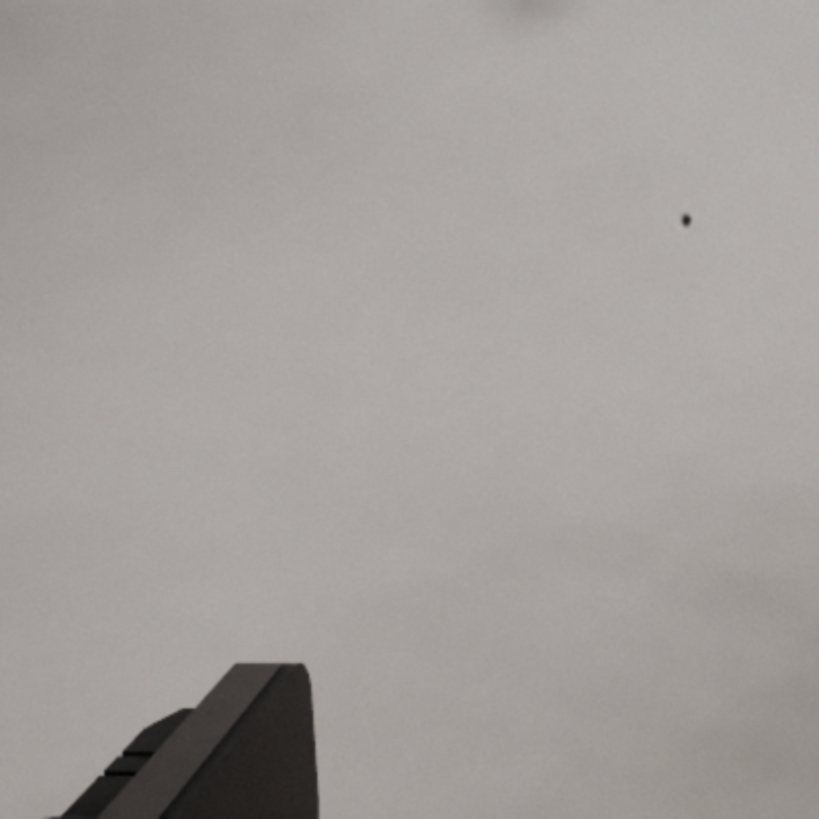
You point straight at pixel (408, 74) after moving 0.10 m left and 0.08 m up.
Pixel (408, 74) lies ahead of the gripper tips, along the gripper axis, by 0.33 m.
The side-to-side move that centers the gripper on pixel (766, 349) is 0.02 m right.
